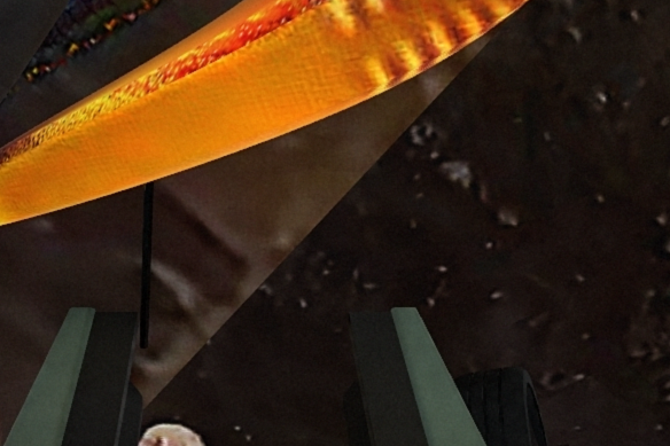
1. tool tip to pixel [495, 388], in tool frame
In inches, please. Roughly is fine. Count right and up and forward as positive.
6, -9, 12
